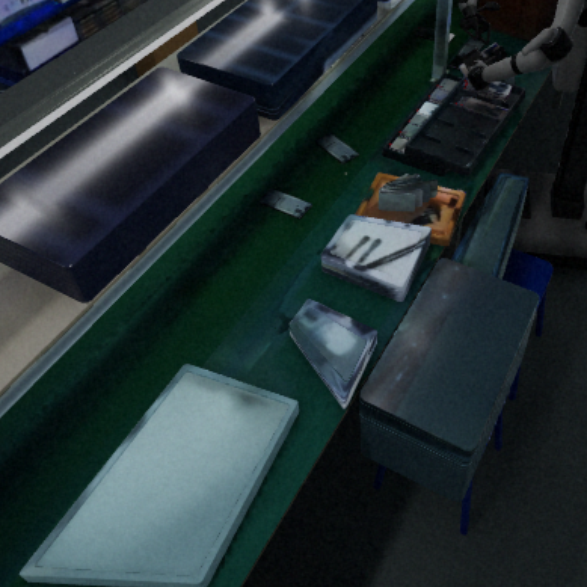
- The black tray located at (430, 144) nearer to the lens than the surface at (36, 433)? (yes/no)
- No.
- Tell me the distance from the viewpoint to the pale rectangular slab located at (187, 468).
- 1.64 m.
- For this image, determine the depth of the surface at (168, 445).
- 1.68 m.
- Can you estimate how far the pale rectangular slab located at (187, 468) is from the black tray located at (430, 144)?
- 1.31 m.
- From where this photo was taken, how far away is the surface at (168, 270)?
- 2.07 m.
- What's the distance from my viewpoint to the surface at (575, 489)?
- 2.29 m.
